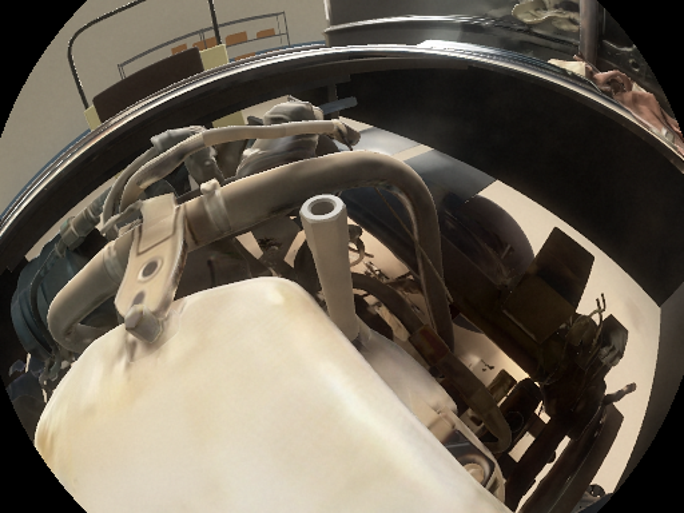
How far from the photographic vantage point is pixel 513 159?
0.419 metres

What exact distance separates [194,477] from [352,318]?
85mm

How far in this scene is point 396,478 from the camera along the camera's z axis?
0.105 feet

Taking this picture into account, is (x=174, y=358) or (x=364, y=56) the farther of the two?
(x=364, y=56)

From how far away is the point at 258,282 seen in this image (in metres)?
0.072

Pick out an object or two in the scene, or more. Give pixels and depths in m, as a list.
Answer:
- grey box spanner (331, 247): 0.070 m

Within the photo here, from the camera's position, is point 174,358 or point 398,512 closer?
point 398,512

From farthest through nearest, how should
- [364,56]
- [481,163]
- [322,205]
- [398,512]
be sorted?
[364,56]
[481,163]
[322,205]
[398,512]

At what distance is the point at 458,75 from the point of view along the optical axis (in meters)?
0.407

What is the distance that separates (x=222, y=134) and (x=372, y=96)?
748 millimetres

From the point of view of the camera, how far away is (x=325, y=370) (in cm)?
4.9

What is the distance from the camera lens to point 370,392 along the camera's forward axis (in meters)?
0.048

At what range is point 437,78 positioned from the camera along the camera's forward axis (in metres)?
0.455

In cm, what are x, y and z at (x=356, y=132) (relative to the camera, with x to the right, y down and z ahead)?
(0.9, -8.1, 15.0)

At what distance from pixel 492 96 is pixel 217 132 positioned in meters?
0.545

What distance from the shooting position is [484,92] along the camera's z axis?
38.6 centimetres

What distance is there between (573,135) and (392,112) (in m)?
0.504

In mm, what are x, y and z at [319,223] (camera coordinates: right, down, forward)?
(-6, -8, 64)
